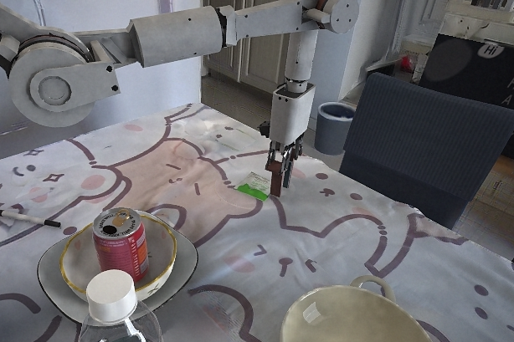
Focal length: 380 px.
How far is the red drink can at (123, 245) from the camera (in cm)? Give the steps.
True span ≈ 6.3 cm
Edge pixels: (94, 249), (146, 242)
Span in pixels = √((146 − 94)² + (249 − 242)²) = 52 px
Depth = focal length × true span / span in pixels = 380 × 6.3 / 52 = 46.0 cm
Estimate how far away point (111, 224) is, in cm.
47.4
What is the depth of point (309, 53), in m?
0.554
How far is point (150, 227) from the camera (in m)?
0.563
